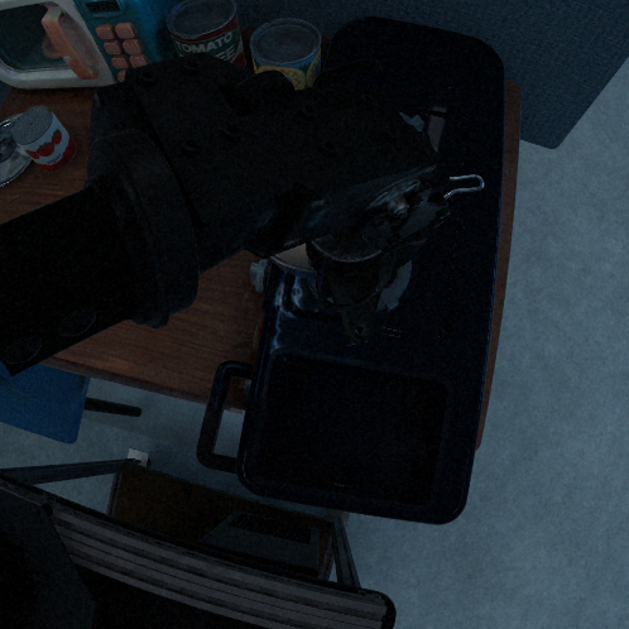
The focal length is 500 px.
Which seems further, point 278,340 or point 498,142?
point 498,142

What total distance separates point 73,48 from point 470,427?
19.34 inches

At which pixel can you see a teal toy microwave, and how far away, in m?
(11, 17), 0.374 m

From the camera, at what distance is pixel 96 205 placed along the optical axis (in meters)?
0.097

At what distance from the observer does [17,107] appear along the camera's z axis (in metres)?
0.482

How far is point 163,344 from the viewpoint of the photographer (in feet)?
1.339

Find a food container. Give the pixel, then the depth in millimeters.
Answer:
(42,126), 400 millimeters

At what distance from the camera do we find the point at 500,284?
418 mm

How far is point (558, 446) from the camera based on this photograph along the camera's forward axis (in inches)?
41.00

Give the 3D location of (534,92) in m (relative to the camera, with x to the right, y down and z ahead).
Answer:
(0.250, -0.265, 0.501)

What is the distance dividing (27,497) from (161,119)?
1.239 ft

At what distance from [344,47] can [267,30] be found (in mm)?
76

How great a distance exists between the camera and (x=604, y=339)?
1.105 metres

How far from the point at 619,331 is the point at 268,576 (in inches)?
44.68

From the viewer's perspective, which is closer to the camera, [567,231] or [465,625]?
[465,625]

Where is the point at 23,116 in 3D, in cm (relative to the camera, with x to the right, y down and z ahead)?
(-28.3, -20.2, 40.5)

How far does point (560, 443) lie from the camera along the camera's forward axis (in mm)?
1043

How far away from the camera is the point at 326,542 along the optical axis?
0.840 meters

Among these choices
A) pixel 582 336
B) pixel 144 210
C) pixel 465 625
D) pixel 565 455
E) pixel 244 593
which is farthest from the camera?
pixel 582 336
